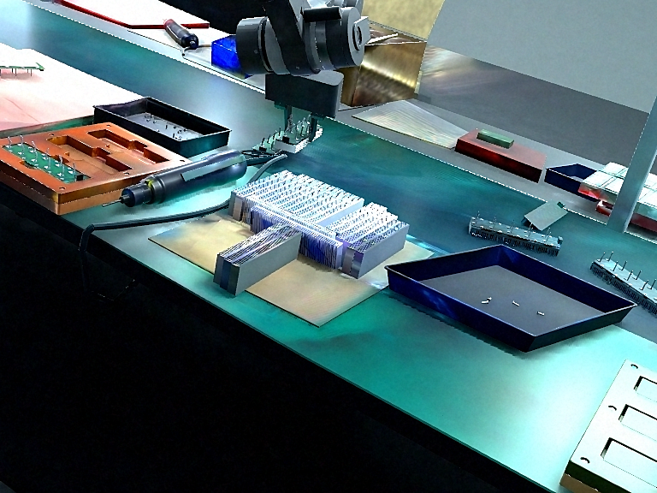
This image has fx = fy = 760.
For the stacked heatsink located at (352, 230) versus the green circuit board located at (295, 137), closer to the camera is the stacked heatsink.
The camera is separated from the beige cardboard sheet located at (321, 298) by 1.08 m.
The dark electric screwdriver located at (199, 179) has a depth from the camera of 1.29 m.
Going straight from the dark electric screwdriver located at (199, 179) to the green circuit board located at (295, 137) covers 0.26 m.
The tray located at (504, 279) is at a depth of 1.25 m.
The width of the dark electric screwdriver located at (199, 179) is 0.05 m.
